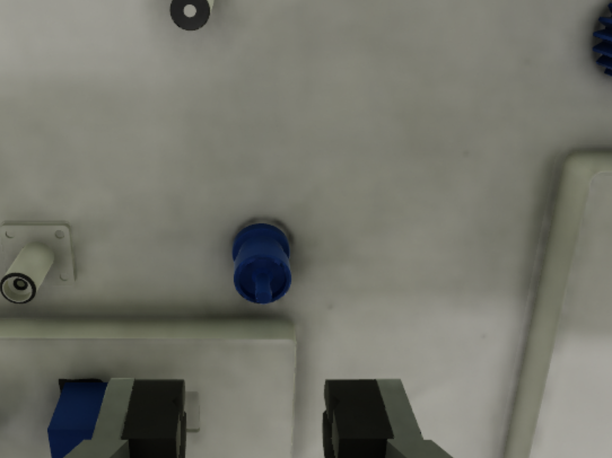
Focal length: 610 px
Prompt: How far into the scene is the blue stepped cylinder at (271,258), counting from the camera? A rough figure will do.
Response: 14 centimetres

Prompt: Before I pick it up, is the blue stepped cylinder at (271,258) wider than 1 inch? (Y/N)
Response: N

